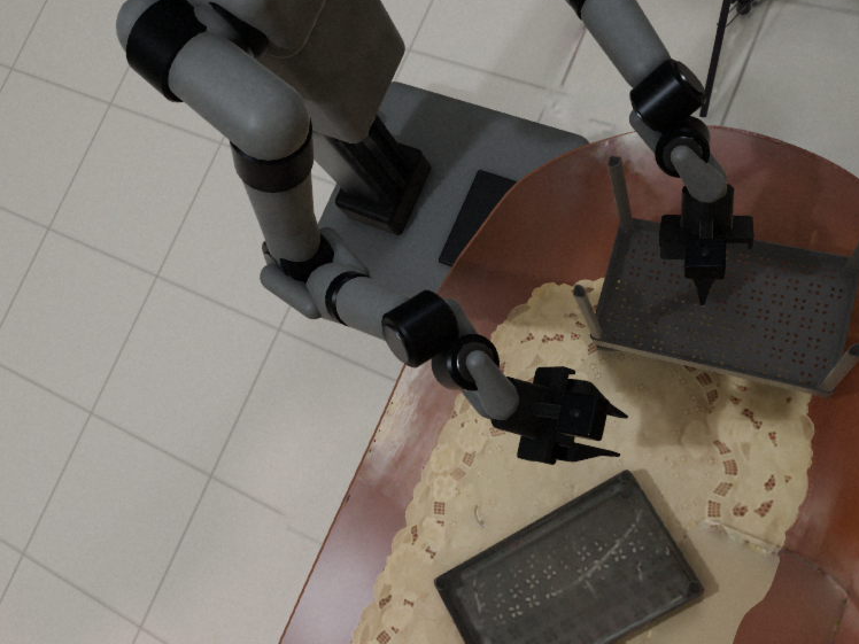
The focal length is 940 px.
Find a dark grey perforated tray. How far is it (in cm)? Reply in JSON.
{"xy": [629, 238], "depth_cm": 120.9}
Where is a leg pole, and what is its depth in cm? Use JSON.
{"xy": [619, 192], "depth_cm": 106.8}
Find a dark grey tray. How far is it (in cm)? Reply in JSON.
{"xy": [594, 571], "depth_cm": 116.0}
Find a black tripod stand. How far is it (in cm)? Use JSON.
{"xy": [743, 8], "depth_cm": 187.5}
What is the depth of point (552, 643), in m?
1.156
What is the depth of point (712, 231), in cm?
103.8
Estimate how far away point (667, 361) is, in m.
1.161
